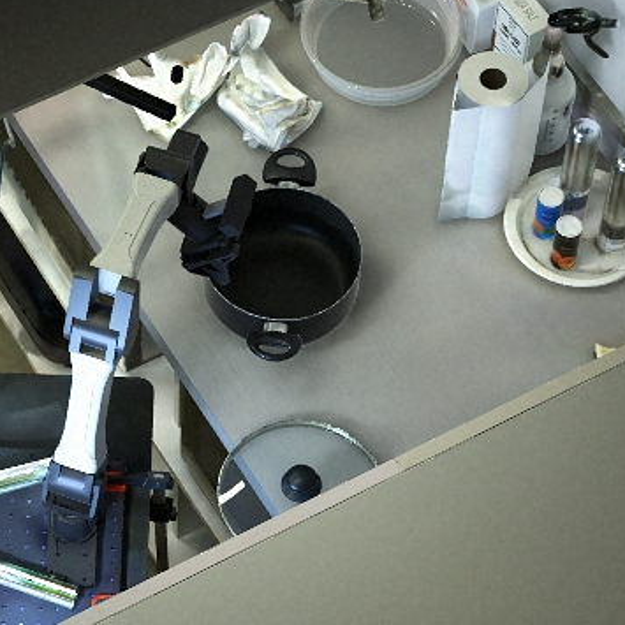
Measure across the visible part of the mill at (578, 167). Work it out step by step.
Physical span: about 5.2 cm
Opposite edges: (561, 164), (594, 171)
Span in the image = sqrt((594 - 561)^2 + (171 - 164)^2) = 34 px
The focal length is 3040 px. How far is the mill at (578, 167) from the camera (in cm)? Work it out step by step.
Distance from the camera = focal length * physical span / span in the image = 3040 * 5.2 / 34 = 464.9 cm
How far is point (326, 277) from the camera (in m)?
4.689
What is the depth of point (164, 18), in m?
2.560
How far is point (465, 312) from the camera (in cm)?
466.2
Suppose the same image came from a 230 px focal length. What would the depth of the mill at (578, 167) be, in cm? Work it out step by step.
Distance from the camera = focal length * physical span / span in the image = 230 * 5.2 / 34 = 35.2 cm
